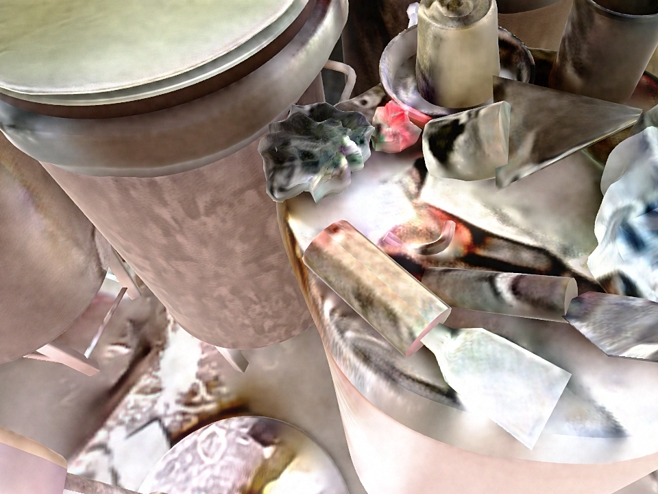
The spot at column 250, row 475 appears at a camera distance of 1014 mm.
In the comparison between the crumpled red ornament near column 399, row 128 and the spot at column 118, row 261, the closer to the camera is the crumpled red ornament near column 399, row 128.
The range from the camera to the spot at column 593, row 132 is 336 mm.
The photo places the spot at column 340, row 145 at a depth of 398 mm.
For the spot at column 27, row 166 versus the spot at column 266, row 432, the deeper object is the spot at column 266, row 432.
The segment joining the crumpled red ornament near column 399, row 128 and the spot at column 266, row 432 has a length of 803 mm.
The estimated depth of the spot at column 654, row 45 from the camera is 400 mm.
From the spot at column 27, row 166 to the spot at column 118, row 261 it is 369 mm.
